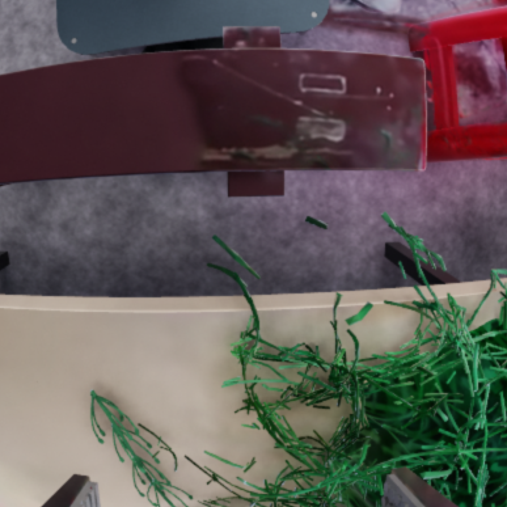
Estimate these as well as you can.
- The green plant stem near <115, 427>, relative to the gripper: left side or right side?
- left
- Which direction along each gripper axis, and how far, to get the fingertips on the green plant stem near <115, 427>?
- 66 millimeters to the left / 18 millimeters down / 100 millimeters forward
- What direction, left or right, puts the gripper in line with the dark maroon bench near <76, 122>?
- left
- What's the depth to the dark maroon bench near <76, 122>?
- 422 millimeters
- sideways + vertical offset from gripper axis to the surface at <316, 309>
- 43 millimeters to the right / 53 millimeters up
